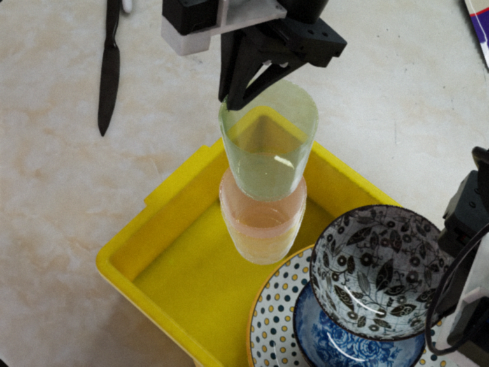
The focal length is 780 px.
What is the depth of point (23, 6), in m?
1.019
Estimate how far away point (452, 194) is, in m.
0.875
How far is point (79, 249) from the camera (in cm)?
85.5
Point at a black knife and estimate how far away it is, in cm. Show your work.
Pixel: (104, 116)
Edges: (101, 67), (119, 69)
Apparent span = sqrt((119 - 101)^2 + (69 - 67)^2) = 18 px
True span: about 2.3 cm
Distance from the camera = focal length * true span / apparent span = 780 * 2.3 / 18 = 99.7 cm
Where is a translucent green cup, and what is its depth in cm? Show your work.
Pixel: (272, 143)
Edges: (226, 154), (316, 129)
Apparent span = sqrt((316 - 226)^2 + (154 - 129)^2) = 93 px
True span: about 8.0 cm
Distance from the camera = focal length * true span / apparent span = 780 * 8.0 / 93 = 67.1 cm
